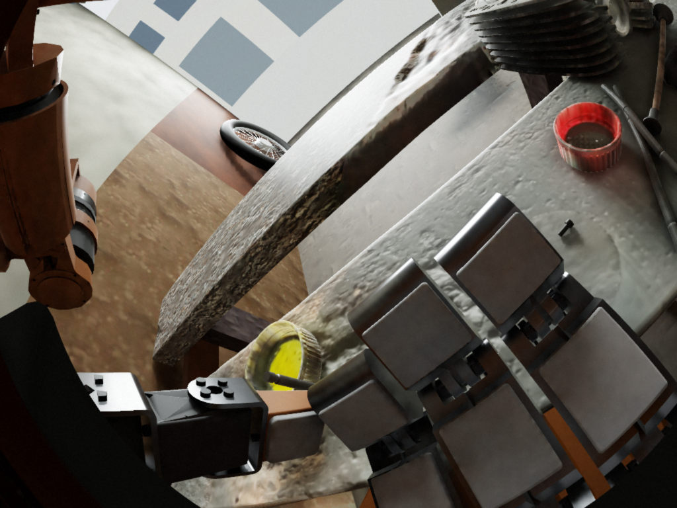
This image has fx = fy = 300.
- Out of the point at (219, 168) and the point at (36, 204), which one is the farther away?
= point at (219, 168)
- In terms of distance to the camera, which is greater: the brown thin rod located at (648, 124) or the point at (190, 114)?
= point at (190, 114)
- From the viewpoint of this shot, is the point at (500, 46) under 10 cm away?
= No
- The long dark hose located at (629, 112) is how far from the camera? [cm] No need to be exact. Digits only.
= 11
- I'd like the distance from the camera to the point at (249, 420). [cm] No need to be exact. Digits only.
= 9
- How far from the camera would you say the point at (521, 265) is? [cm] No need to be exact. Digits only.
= 7
